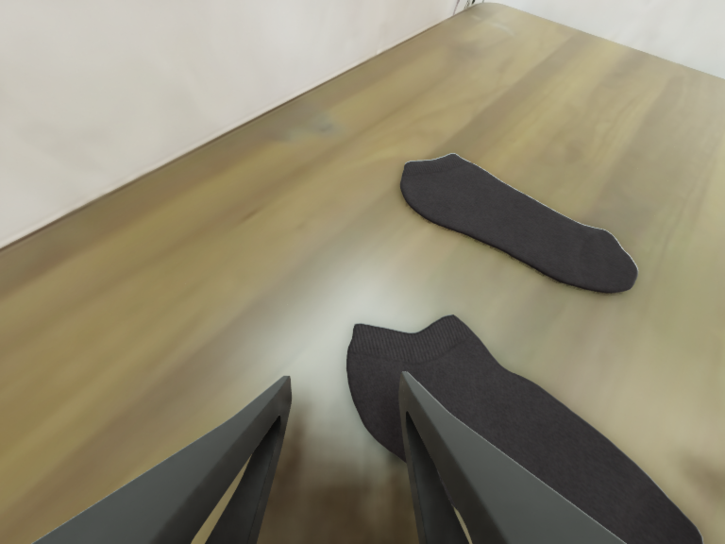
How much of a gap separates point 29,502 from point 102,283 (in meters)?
0.12

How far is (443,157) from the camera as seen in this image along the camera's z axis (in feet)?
0.76

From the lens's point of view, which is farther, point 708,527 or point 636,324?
point 636,324

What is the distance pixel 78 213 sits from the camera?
0.647 ft

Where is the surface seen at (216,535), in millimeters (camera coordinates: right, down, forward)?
(-42, 75, 68)

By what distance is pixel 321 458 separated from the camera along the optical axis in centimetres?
12.9

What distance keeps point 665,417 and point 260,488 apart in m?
0.23

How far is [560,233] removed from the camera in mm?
195

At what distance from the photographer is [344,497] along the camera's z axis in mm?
123

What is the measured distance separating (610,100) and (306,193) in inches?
15.50

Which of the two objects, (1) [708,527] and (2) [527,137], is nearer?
(1) [708,527]

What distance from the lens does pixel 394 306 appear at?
0.554 feet

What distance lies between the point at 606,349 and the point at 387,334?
0.485 feet

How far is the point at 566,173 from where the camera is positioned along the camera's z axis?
0.770ft

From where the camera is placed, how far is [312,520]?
0.388 ft

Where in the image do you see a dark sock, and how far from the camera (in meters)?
(504, 211), 0.204 meters

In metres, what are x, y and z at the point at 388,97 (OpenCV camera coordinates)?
(0.031, -0.209, 0.285)

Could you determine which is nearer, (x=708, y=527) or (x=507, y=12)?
(x=708, y=527)
